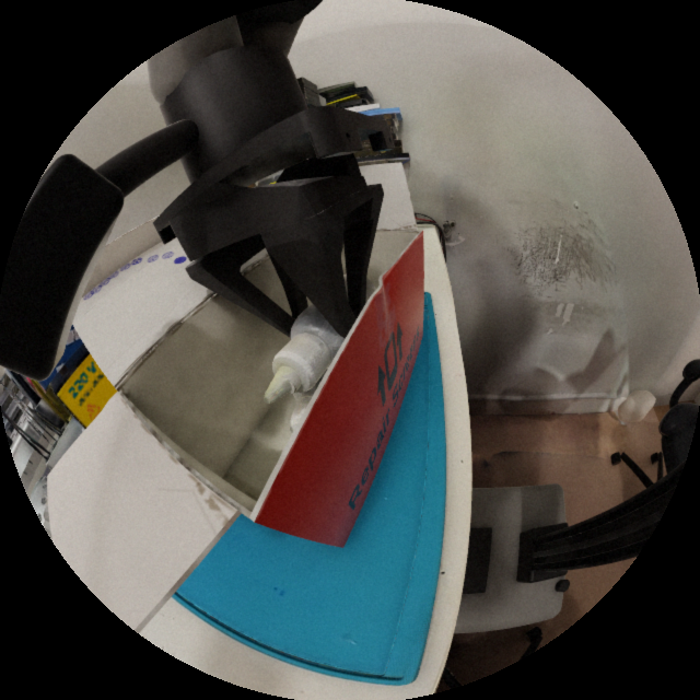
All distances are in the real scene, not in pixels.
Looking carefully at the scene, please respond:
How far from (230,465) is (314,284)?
0.443ft

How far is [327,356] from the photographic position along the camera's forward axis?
115 mm

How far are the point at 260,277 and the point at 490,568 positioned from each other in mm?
803

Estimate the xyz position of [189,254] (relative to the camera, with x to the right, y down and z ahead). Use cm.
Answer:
(-6.7, -4.0, 8.2)

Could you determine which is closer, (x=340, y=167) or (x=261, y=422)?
(x=340, y=167)

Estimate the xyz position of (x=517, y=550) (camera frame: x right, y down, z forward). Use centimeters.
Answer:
(46.6, 55.8, 39.6)

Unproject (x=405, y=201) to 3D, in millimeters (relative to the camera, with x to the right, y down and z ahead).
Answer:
(38, -103, 145)

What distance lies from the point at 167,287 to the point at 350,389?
12.0 cm

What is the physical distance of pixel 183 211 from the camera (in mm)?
66

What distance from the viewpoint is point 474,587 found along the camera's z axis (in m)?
0.35

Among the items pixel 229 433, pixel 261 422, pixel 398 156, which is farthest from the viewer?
pixel 398 156

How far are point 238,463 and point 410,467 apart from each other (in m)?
0.11

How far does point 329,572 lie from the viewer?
8.7 cm

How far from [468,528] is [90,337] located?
0.738 feet

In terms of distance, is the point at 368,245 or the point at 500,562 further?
the point at 500,562

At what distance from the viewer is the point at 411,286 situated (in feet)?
0.46

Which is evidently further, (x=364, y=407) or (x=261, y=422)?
(x=261, y=422)

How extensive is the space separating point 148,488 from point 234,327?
109 millimetres

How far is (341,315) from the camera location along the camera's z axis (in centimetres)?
10.2

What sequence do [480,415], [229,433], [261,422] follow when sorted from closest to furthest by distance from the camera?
[229,433] → [261,422] → [480,415]

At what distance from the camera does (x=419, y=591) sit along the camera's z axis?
0.07 metres

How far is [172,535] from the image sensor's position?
28mm

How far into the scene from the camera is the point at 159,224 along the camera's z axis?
0.08m
